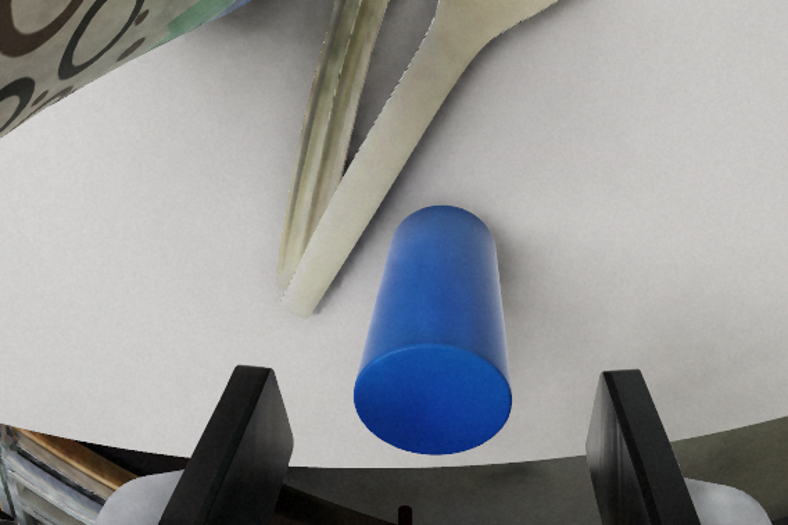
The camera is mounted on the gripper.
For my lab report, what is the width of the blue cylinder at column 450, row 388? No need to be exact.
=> approximately 3cm
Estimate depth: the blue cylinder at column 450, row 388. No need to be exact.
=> approximately 9cm
